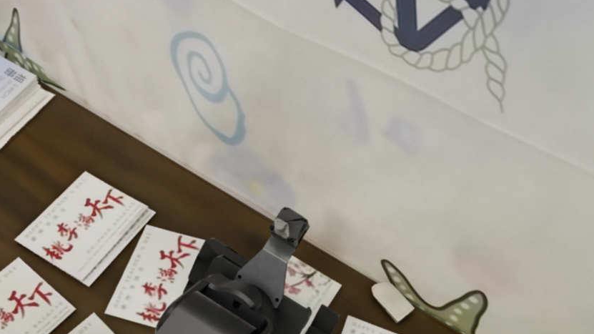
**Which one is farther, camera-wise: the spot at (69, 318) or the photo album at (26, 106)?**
The more distant is the photo album at (26, 106).

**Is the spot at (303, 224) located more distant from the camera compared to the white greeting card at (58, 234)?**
nope

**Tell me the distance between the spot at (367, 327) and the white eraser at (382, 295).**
1.5 in or so.

